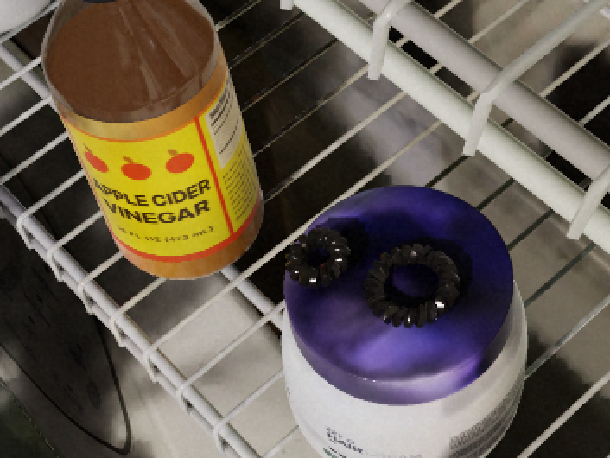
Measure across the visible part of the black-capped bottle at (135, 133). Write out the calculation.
Actual size ≈ 6.9 cm
Edge pixels: (76, 153), (236, 100)
Apparent size = √((236 − 76)² + (153 − 100)²) = 169 px
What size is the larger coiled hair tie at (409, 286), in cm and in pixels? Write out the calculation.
Actual size ≈ 3.6 cm
Edge pixels: (364, 286), (459, 286)
Apparent size = 459 − 364 = 95 px
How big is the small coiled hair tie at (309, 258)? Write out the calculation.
Actual size ≈ 2.5 cm
Edge pixels: (287, 258), (349, 258)
Apparent size = 349 − 287 = 62 px
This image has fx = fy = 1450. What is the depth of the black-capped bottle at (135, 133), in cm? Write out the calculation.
Distance from the camera = focal length × actual size ÷ apparent size = 1450 × 6.9 ÷ 169 = 59.2 cm
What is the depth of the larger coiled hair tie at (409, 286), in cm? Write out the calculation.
Distance from the camera = focal length × actual size ÷ apparent size = 1450 × 3.6 ÷ 95 = 54.9 cm
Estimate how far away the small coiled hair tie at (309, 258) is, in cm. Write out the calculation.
Distance from the camera = focal length × actual size ÷ apparent size = 1450 × 2.5 ÷ 62 = 58.5 cm
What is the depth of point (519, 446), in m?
1.371
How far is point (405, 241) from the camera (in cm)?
57.0
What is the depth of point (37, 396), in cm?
95.3
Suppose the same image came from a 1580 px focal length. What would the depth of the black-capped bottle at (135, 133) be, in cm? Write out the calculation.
Distance from the camera = focal length × actual size ÷ apparent size = 1580 × 6.9 ÷ 169 = 64.5 cm
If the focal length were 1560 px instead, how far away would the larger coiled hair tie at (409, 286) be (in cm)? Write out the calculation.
Distance from the camera = focal length × actual size ÷ apparent size = 1560 × 3.6 ÷ 95 = 59.1 cm
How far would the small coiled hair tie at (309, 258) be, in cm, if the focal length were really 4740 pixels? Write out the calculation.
Distance from the camera = focal length × actual size ÷ apparent size = 4740 × 2.5 ÷ 62 = 191.1 cm
